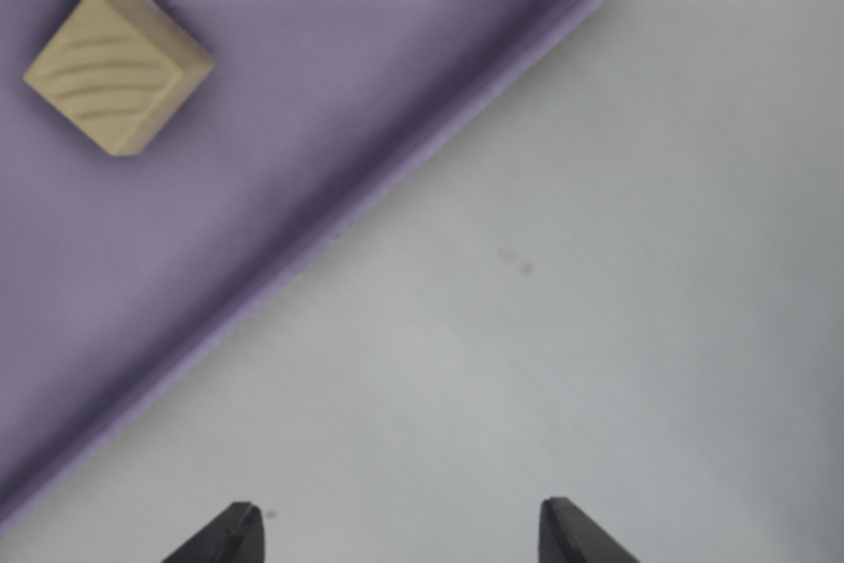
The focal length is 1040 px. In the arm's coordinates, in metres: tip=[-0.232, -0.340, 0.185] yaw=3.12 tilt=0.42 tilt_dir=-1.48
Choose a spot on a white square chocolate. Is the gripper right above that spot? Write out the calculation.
White square chocolate: pixel (107, 44)
Spot straight below the gripper: (417, 271)
Error right in the picture ≈ -0.058 m
Error up in the picture ≈ 0.051 m
Picture right, in the arm's axes = (cos(yaw), sin(yaw)) = (cos(3.12), sin(3.12)) = (-1.000, 0.022)
Picture up, in the arm's axes = (-sin(yaw), cos(yaw)) = (-0.022, -1.000)
Move = error right × picture right + error up × picture up = -0.058 × (-1.000, 0.022) + 0.051 × (-0.022, -1.000) = (0.057, -0.052) m
New position = tip + move = (-0.232, -0.340) + (0.057, -0.052) = (-0.175, -0.392) m
Length of the move = √(0.057² + (-0.052)²) = 0.077 m
Lined up (within 0.02 m)? 0.077 ≥ 0.02, so no
